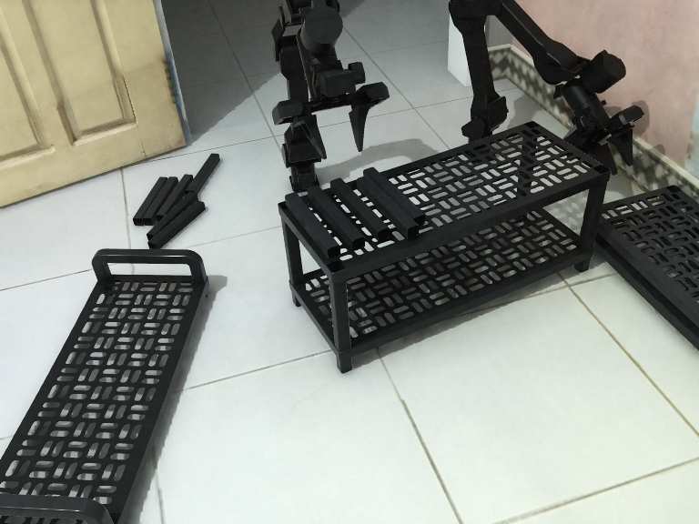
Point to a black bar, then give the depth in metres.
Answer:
(196, 186), 1.645 metres

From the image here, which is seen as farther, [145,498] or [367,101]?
[367,101]

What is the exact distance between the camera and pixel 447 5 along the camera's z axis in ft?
7.882

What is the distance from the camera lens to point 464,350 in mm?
1223

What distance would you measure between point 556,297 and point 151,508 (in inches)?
31.49

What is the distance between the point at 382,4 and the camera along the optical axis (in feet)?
8.492

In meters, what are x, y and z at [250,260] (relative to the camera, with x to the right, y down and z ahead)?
(-0.207, -0.003, 1.451)

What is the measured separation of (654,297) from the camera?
125.1 cm

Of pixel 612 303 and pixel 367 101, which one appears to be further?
pixel 612 303

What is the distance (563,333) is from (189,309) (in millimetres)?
684

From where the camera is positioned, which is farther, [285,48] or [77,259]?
[77,259]

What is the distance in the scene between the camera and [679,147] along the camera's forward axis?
1444 millimetres

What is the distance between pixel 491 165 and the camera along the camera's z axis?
4.156 feet

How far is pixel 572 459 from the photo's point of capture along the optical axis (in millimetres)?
1041

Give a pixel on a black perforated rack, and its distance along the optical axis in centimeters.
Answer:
(612, 238), 133.2 centimeters

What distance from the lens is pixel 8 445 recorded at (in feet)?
3.526

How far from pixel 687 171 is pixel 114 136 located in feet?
4.311

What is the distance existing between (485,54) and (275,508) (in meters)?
1.080

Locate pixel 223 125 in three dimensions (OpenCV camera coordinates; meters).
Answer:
(-0.348, -0.376, 1.916)
